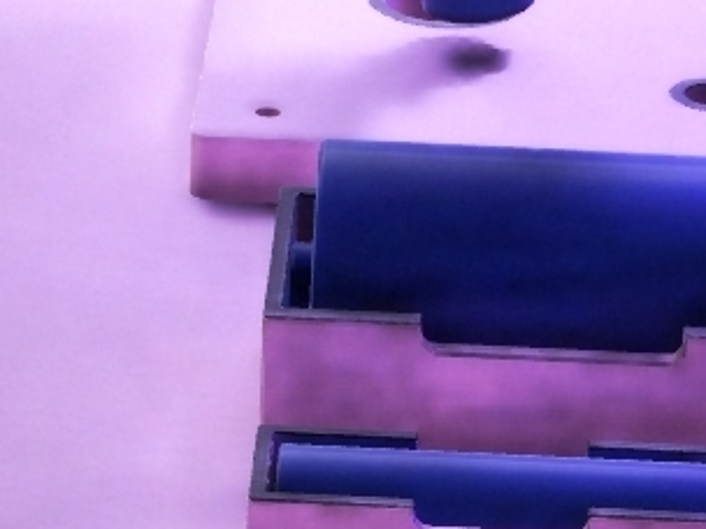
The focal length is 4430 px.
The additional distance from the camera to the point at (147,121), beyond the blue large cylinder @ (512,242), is 106 millimeters.
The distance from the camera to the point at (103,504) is 504 millimeters.
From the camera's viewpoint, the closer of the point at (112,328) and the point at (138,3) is the point at (112,328).
